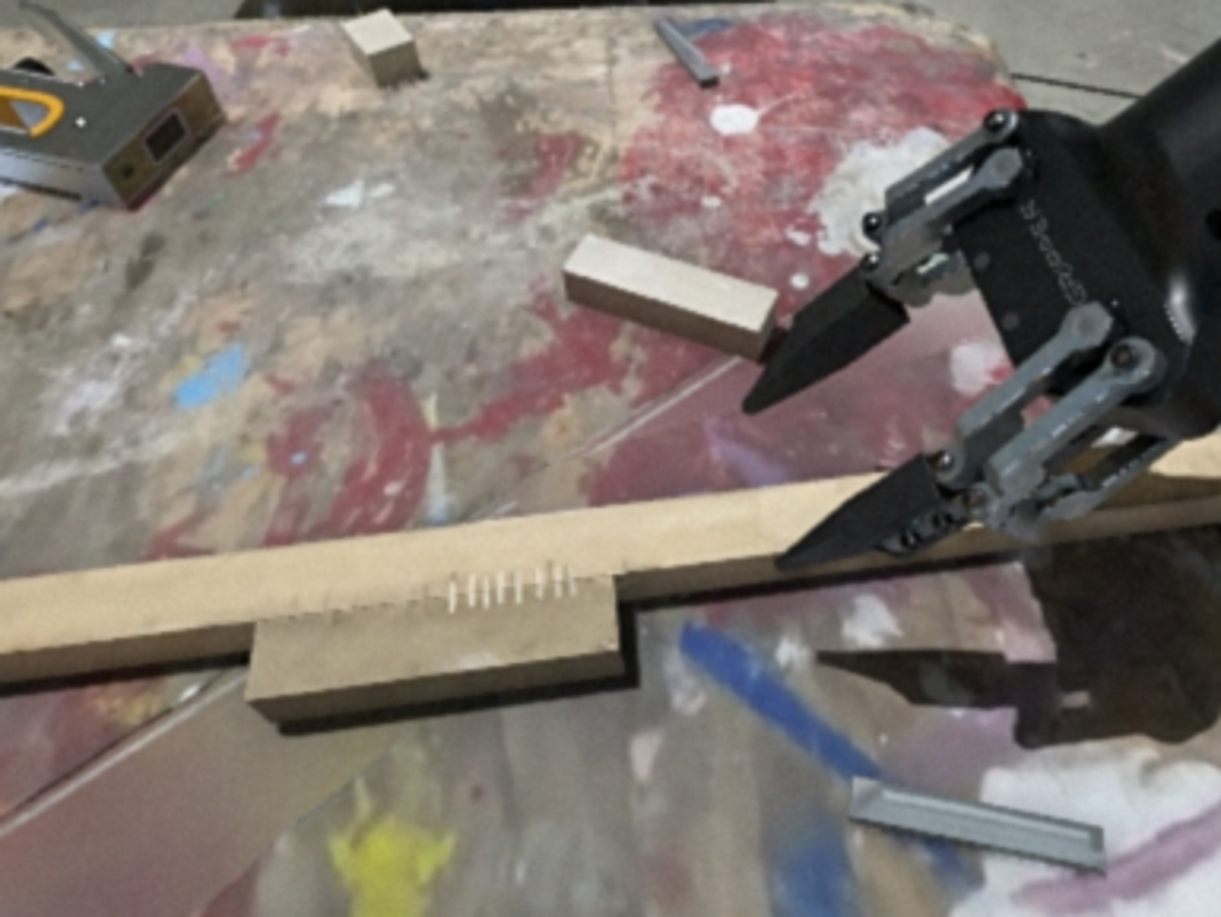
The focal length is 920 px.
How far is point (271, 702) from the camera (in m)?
0.263
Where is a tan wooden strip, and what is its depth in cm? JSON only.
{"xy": [382, 591], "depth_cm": 28.0}
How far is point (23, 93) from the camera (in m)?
0.431
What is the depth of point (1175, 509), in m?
0.307
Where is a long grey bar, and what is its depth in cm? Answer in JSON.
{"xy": [1016, 842], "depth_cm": 25.1}
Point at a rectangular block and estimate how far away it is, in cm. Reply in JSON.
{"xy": [702, 296], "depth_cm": 35.9}
